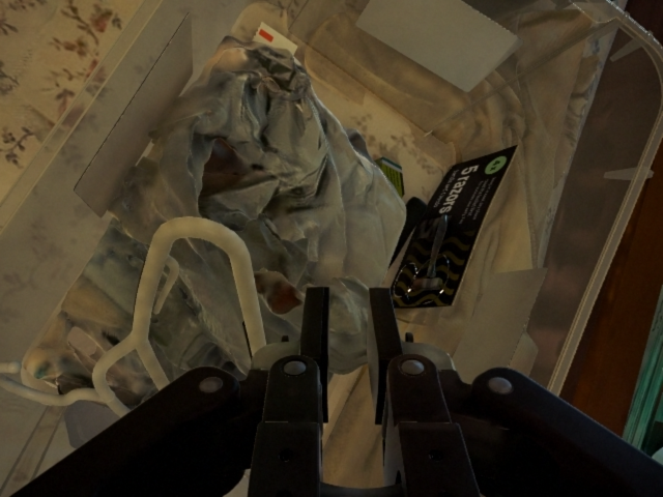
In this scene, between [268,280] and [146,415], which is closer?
[146,415]

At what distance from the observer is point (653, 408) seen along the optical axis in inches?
27.49

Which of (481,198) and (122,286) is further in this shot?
(481,198)

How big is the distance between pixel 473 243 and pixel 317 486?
0.496m

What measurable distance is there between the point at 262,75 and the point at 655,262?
0.489 meters

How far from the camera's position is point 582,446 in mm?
101

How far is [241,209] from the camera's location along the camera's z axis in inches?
17.90

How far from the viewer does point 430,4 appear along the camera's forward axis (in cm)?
48.4

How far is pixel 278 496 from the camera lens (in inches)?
3.47

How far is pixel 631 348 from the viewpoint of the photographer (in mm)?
608

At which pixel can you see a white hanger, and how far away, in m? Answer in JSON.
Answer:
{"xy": [116, 353], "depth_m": 0.341}

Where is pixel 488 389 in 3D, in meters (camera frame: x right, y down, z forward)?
(0.034, 0.030, 0.117)

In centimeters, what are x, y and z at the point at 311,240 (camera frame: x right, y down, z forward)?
(-1.8, -0.7, 48.5)

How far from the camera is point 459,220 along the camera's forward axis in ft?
1.966

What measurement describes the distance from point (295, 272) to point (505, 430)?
0.303m

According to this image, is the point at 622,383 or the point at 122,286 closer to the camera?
the point at 122,286

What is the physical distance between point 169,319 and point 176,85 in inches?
7.67

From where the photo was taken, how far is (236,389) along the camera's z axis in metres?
0.118
